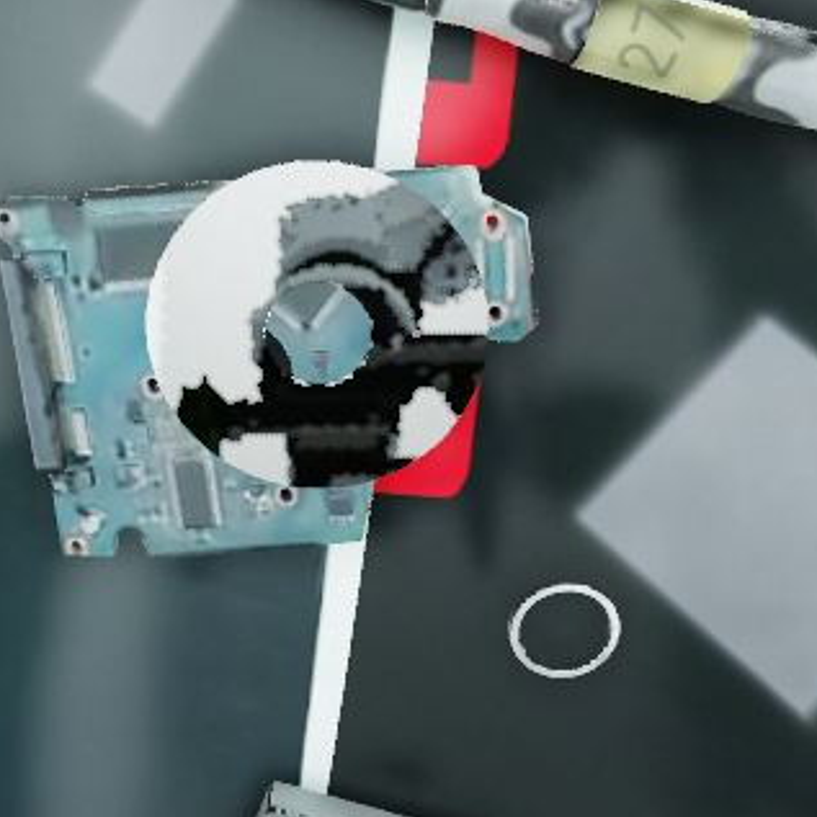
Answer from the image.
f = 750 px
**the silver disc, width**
About 64 mm.

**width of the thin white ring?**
Around 24 mm across.

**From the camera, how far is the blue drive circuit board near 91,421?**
Estimated at 147 mm.

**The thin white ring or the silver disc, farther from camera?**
The thin white ring, it's more distant.

